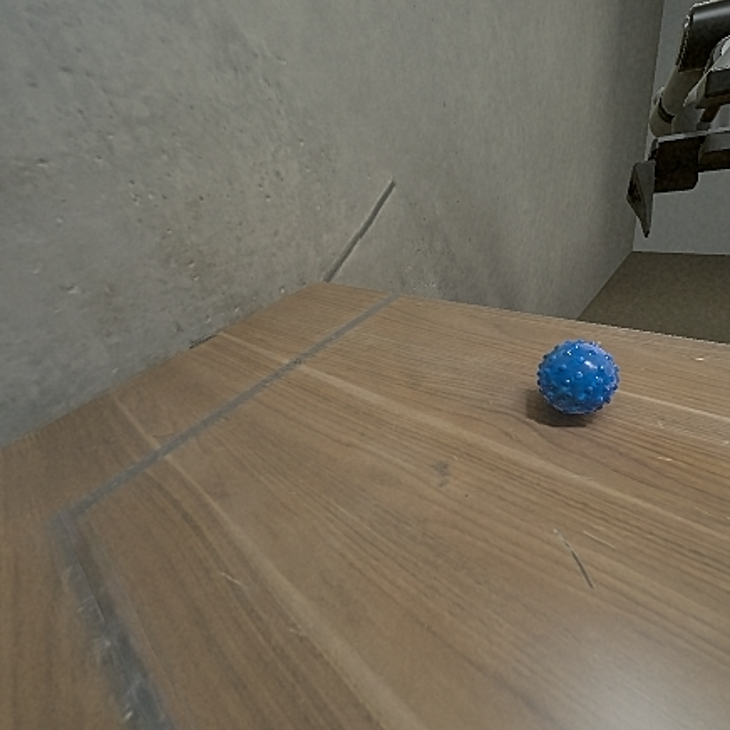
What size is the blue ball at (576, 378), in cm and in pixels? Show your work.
True size ≈ 5.9 cm
Edges: (574, 413), (580, 340)
Size in the image = √((580 - 574)² + (413 - 340)²) = 73 px
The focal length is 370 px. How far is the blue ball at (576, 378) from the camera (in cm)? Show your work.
Distance = focal length · true size / size in the image = 370 · 5.9 / 73 = 29.9 cm
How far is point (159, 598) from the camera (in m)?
0.254
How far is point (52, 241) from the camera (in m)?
0.452
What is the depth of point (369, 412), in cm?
37.3
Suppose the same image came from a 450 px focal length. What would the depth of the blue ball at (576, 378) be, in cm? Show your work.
Distance = focal length · true size / size in the image = 450 · 5.9 / 73 = 36.4 cm
